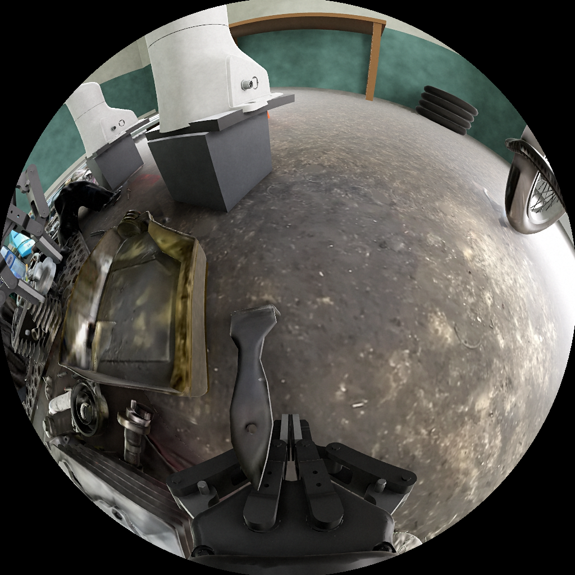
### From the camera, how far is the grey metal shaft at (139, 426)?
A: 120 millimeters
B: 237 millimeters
A

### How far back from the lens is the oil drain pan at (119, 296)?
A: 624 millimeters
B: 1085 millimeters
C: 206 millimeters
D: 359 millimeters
C

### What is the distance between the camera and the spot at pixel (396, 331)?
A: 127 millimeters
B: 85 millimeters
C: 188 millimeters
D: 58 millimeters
C

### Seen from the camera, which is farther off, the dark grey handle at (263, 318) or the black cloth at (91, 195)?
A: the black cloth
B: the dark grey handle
A

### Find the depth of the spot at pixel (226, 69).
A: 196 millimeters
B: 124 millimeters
B

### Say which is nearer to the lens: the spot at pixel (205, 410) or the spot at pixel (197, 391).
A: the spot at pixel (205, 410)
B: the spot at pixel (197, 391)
B

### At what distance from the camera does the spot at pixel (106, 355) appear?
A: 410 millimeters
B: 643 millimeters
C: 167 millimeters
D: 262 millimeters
C

